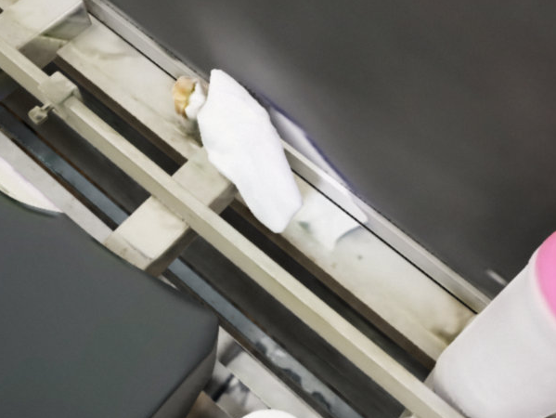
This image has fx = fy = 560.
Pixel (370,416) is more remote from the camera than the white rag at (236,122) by 661 millimetres.
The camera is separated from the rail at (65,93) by 412 millimetres.
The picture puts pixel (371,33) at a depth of 304 millimetres.
